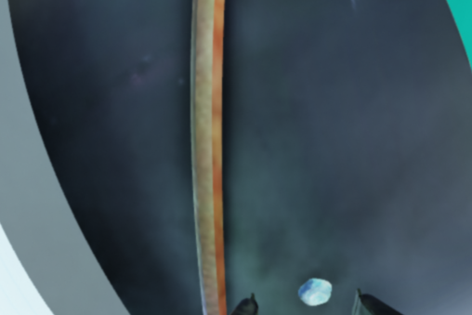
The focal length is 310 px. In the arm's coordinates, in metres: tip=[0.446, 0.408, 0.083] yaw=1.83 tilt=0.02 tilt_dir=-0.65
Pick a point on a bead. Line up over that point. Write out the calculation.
Bead: at (310, 291)
Going straight down, the gripper lands at: (302, 296)
Gap right in the image ≈ 0.003 m
Gap up in the image ≈ 0.002 m
Image right, in the arm's axes = (cos(yaw), sin(yaw)) = (cos(1.83), sin(1.83)) = (-0.256, 0.967)
Image up, in the arm's axes = (-sin(yaw), cos(yaw)) = (-0.967, -0.256)
Move = gap right × image right + gap up × image up = 0.003 × (-0.256, 0.967) + 0.002 × (-0.967, -0.256) = (-0.003, 0.002) m
Target = tip + move = (0.446, 0.408) + (-0.003, 0.002) = (0.443, 0.410) m
Length of the move = √((-0.003)² + 0.002²) = 0.004 m
Lined up to begin with (within 0.02 m)? 0.004 < 0.02, so yes
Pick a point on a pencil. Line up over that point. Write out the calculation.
Pencil: at (209, 86)
Going straight down, the gripper lands at: (302, 296)
Gap right in the image ≈ -0.025 m
Gap up in the image ≈ 0.061 m
Image right, in the arm's axes = (cos(yaw), sin(yaw)) = (cos(1.83), sin(1.83)) = (-0.256, 0.967)
Image up, in the arm's axes = (-sin(yaw), cos(yaw)) = (-0.967, -0.256)
Move = gap right × image right + gap up × image up = -0.025 × (-0.256, 0.967) + 0.061 × (-0.967, -0.256) = (-0.053, -0.040) m
Target = tip + move = (0.446, 0.408) + (-0.053, -0.040) = (0.393, 0.368) m
Length of the move = √((-0.053)² + (-0.040)²) = 0.066 m
Lined up to begin with (within 0.02 m)? 0.066 ≥ 0.02, so no
